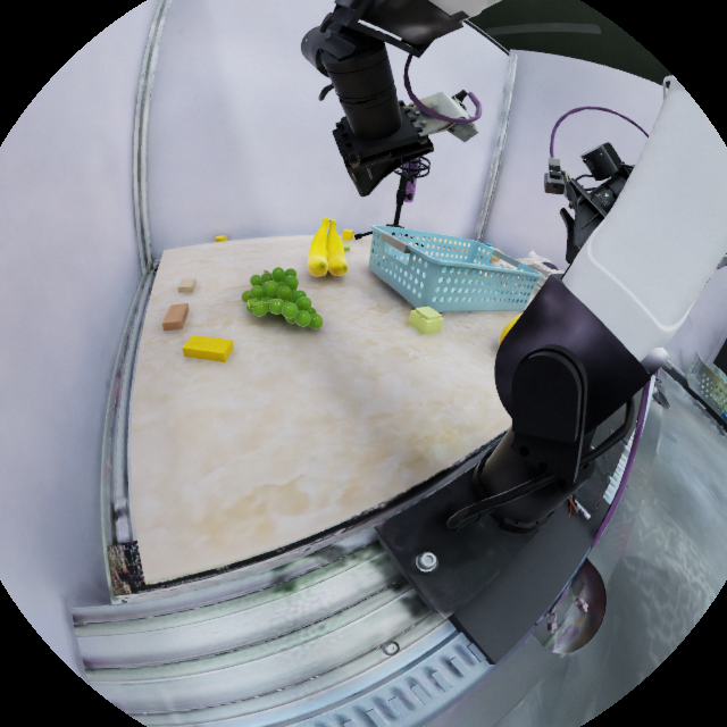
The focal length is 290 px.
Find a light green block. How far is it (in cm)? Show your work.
Pixel: (431, 323)
Endpoints: (411, 310), (440, 330)
Size in the image = √((440 - 411)² + (330 - 310)²) = 35 px
Physical size ≈ 4.8 cm
Distance from the camera = focal length · physical size / size in the image = 290 · 4.8 / 35 = 39.8 cm
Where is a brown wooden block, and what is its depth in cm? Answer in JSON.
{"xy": [181, 314], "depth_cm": 31.2}
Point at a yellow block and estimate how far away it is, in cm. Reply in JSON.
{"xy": [201, 347], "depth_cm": 26.6}
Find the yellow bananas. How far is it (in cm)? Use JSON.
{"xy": [324, 253], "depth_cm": 51.0}
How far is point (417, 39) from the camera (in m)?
0.132
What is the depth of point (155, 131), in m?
0.390
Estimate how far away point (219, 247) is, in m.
0.590
